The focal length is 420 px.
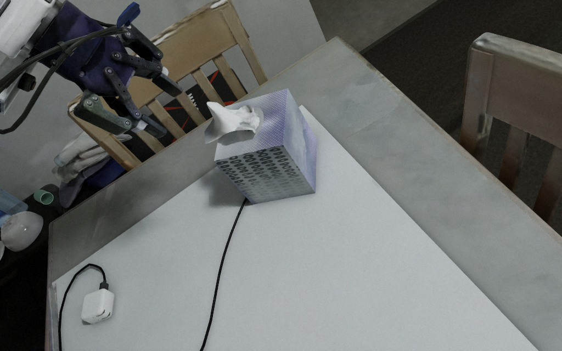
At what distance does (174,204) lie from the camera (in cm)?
78.4

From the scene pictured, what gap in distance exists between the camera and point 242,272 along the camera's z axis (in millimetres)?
635

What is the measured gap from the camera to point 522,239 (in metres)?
0.501

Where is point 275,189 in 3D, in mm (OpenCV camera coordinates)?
(-9, 22, 659)

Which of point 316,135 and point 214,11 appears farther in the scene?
point 214,11

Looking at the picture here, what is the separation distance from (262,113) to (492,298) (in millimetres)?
385

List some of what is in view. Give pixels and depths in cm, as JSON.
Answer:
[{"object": "white charger", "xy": [96, 304], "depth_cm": 68.1}, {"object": "white bowl", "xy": [12, 238], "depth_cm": 147.2}, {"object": "wooden chair", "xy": [184, 52], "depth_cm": 93.0}, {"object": "black charging cable", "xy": [205, 336], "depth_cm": 59.6}, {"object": "tissue", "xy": [226, 117], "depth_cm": 59.6}]

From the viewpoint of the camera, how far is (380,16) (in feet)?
6.859

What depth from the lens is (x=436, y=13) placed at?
1.930m

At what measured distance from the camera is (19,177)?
176.2 cm

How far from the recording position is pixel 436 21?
6.235 feet

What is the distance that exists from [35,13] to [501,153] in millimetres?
1409

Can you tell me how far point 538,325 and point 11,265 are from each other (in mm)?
1617

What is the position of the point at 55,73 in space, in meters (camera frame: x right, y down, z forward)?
(-0.837, -0.377, 1.547)

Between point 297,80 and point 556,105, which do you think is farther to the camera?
point 297,80

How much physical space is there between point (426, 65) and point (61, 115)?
150.9 cm

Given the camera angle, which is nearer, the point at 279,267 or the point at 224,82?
the point at 279,267

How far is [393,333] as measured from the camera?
0.498m
